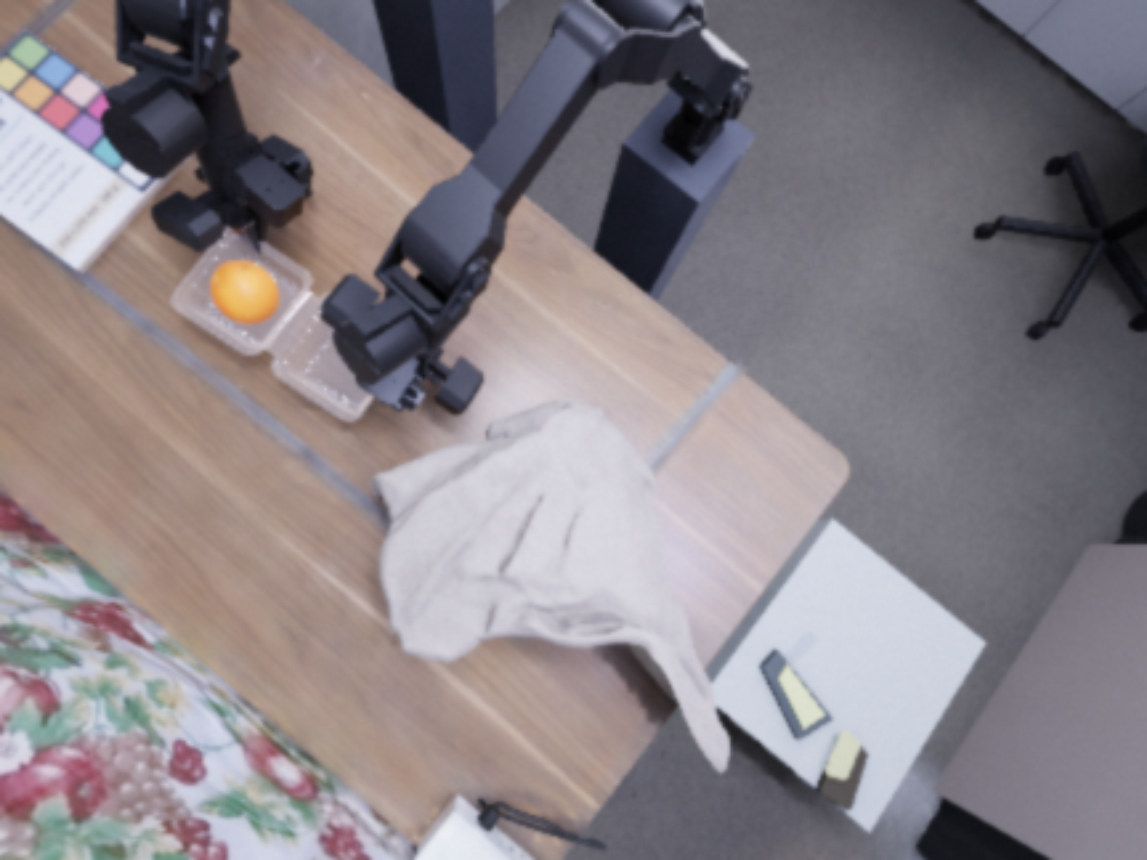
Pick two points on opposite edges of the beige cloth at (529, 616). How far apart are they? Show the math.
Actual span ≈ 28.9 cm
Edges: (406, 652), (666, 578)
Span in the image = √((666 − 406)² + (652 − 578)²) = 270 px
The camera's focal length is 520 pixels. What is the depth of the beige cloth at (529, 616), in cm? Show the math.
Depth = focal length × actual span ÷ span in the image = 520 × 28.9 ÷ 270 = 55.7 cm
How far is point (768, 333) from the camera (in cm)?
166.1
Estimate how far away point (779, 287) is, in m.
1.680
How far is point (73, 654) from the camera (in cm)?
48.6
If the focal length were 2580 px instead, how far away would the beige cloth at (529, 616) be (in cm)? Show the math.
Depth = focal length × actual span ÷ span in the image = 2580 × 28.9 ÷ 270 = 276.2 cm
